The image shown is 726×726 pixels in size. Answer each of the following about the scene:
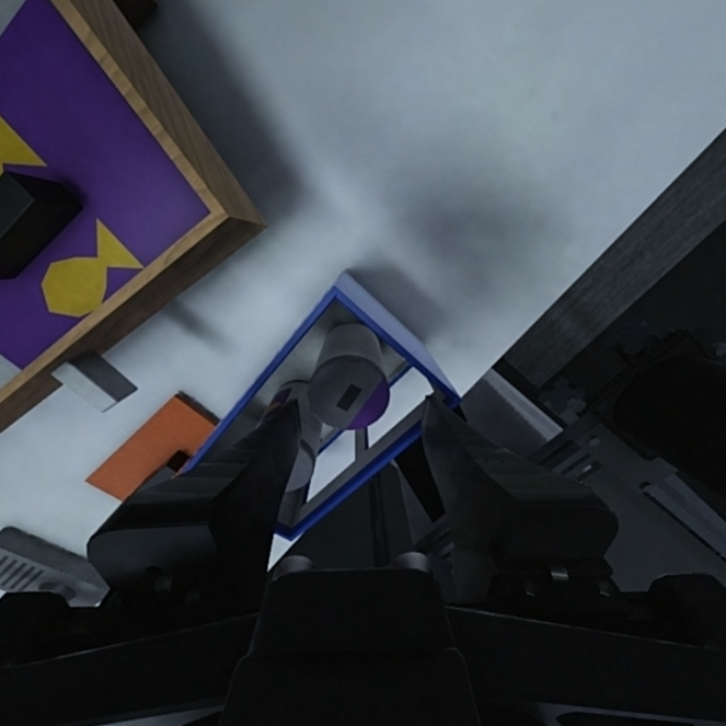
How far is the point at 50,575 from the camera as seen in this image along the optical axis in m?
0.294

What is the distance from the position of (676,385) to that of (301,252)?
0.261 meters

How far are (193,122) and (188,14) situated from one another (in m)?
0.080

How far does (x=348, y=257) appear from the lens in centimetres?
18.1

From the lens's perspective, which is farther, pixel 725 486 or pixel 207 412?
pixel 207 412

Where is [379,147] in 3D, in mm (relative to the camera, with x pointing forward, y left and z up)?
(157, -11, 130)

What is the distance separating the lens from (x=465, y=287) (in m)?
0.190

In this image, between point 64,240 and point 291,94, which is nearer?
point 64,240

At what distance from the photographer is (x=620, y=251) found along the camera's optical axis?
875mm

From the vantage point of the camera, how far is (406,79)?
0.475 ft

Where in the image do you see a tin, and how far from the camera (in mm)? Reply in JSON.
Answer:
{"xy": [343, 387], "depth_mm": 132}

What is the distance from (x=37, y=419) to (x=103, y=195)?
0.243 meters

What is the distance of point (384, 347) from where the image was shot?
20.0 cm

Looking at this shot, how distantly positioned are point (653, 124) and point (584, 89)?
0.050 meters

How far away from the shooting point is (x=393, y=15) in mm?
135

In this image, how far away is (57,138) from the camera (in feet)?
0.352

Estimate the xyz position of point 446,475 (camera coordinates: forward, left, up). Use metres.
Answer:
(0.092, -0.031, -0.041)

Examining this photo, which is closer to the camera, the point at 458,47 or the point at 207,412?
the point at 458,47
